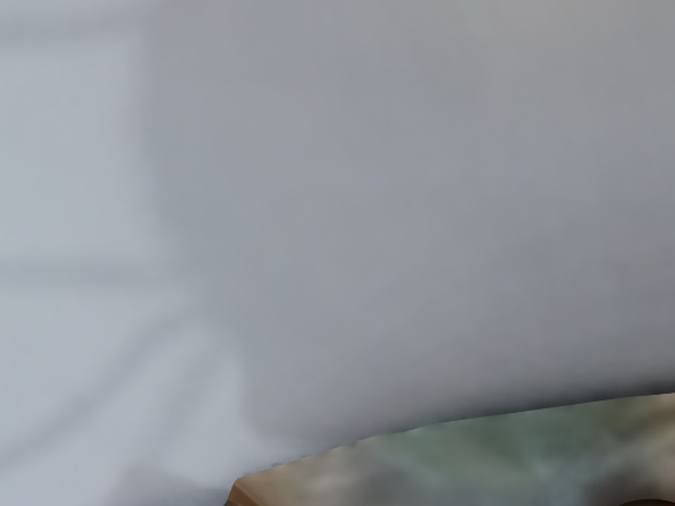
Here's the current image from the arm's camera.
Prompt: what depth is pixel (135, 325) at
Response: 10.2 in

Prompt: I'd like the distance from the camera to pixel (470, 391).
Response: 9.6 in

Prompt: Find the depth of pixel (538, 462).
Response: 9.3 in

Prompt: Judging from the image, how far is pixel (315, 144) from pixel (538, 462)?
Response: 3.6 in

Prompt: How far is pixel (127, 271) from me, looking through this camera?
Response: 10.0 in

